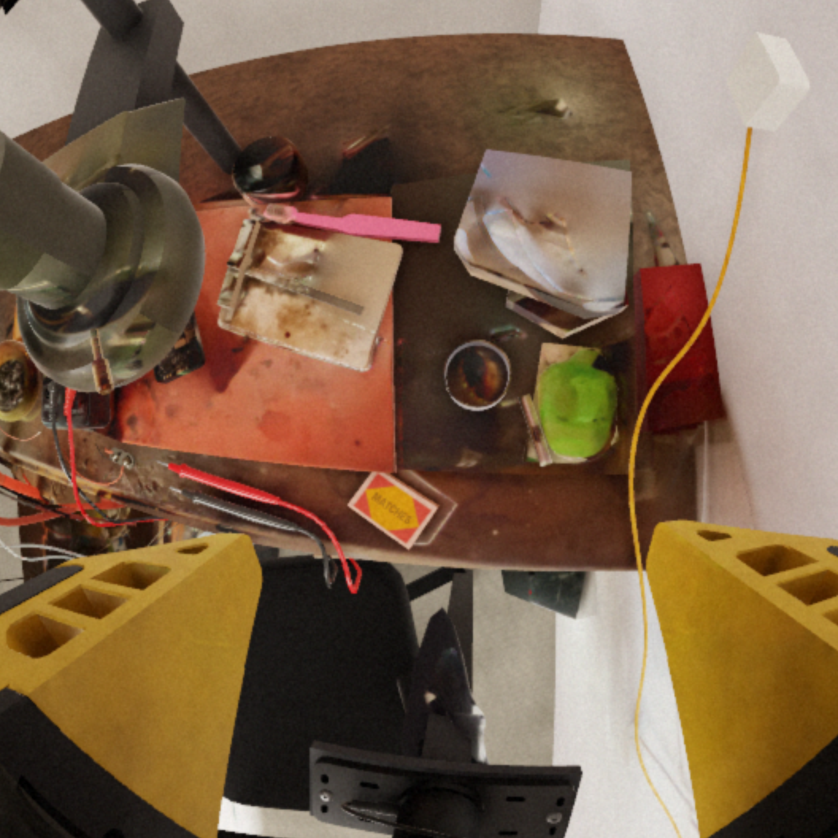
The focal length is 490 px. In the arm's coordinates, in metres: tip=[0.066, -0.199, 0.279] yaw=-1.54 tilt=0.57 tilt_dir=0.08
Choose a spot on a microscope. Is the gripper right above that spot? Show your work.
Microscope: pixel (92, 313)
Where the gripper would land: (465, 483)
Gap right in the picture ≈ -0.133 m
Gap up in the picture ≈ 0.070 m
Picture right, in the arm's axes = (cos(yaw), sin(yaw)) = (cos(-1.54), sin(-1.54)) = (0.031, -1.000)
Picture up, in the arm's axes = (-sin(yaw), cos(yaw)) = (1.000, 0.031)
Move = gap right × picture right + gap up × picture up = -0.133 × (0.031, -1.000) + 0.070 × (1.000, 0.031) = (0.066, 0.135) m
Target = tip + move = (0.066, -0.199) + (0.066, 0.135) = (0.132, -0.064) m
Length of the move = √(0.066² + 0.135²) = 0.150 m
Lined up (within 0.02 m)? 0.150 ≥ 0.02, so no
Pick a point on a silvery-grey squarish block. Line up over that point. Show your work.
Silvery-grey squarish block: pixel (548, 211)
Where the gripper would land: (465, 483)
Gap right in the picture ≈ 0.062 m
Gap up in the picture ≈ 0.172 m
Picture right, in the arm's axes = (cos(yaw), sin(yaw)) = (cos(-1.54), sin(-1.54)) = (0.031, -1.000)
Picture up, in the arm's axes = (-sin(yaw), cos(yaw)) = (1.000, 0.031)
Move = gap right × picture right + gap up × picture up = 0.062 × (0.031, -1.000) + 0.172 × (1.000, 0.031) = (0.174, -0.057) m
Target = tip + move = (0.066, -0.199) + (0.174, -0.057) = (0.240, -0.256) m
Length of the move = √(0.174² + (-0.057)²) = 0.183 m
Already lined up (within 0.02 m)? 0.183 ≥ 0.02, so no
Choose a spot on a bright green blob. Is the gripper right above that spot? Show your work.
Bright green blob: pixel (570, 435)
Where the gripper would land: (465, 483)
Gap right in the picture ≈ 0.068 m
Gap up in the picture ≈ 0.028 m
Picture right, in the arm's axes = (cos(yaw), sin(yaw)) = (cos(-1.54), sin(-1.54)) = (0.031, -1.000)
Picture up, in the arm's axes = (-sin(yaw), cos(yaw)) = (1.000, 0.031)
Move = gap right × picture right + gap up × picture up = 0.068 × (0.031, -1.000) + 0.028 × (1.000, 0.031) = (0.030, -0.067) m
Target = tip + move = (0.066, -0.199) + (0.030, -0.067) = (0.096, -0.266) m
Length of the move = √(0.030² + (-0.067)²) = 0.073 m
Lined up (within 0.02 m)? 0.073 ≥ 0.02, so no
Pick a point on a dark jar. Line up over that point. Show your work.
Dark jar: pixel (257, 162)
Where the gripper would land: (465, 483)
Gap right in the picture ≈ -0.152 m
Gap up in the picture ≈ 0.244 m
Picture right, in the arm's axes = (cos(yaw), sin(yaw)) = (cos(-1.54), sin(-1.54)) = (0.031, -1.000)
Picture up, in the arm's axes = (-sin(yaw), cos(yaw)) = (1.000, 0.031)
Move = gap right × picture right + gap up × picture up = -0.152 × (0.031, -1.000) + 0.244 × (1.000, 0.031) = (0.239, 0.160) m
Target = tip + move = (0.066, -0.199) + (0.239, 0.160) = (0.305, -0.039) m
Length of the move = √(0.239² + 0.160²) = 0.288 m
Already lined up (within 0.02 m)? 0.288 ≥ 0.02, so no
